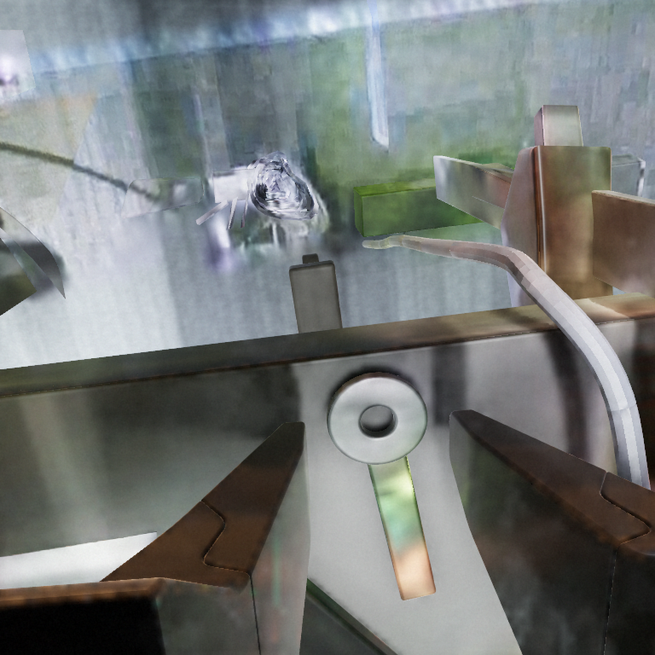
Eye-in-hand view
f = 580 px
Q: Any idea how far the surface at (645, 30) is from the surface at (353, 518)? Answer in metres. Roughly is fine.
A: 1.01 metres
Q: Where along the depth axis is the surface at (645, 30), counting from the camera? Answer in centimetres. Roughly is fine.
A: 88 centimetres
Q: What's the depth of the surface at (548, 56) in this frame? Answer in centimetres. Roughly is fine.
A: 88 centimetres
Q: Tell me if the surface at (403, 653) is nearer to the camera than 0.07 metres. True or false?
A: false
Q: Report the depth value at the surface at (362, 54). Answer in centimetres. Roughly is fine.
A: 86 centimetres
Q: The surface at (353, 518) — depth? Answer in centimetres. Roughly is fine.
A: 12 centimetres
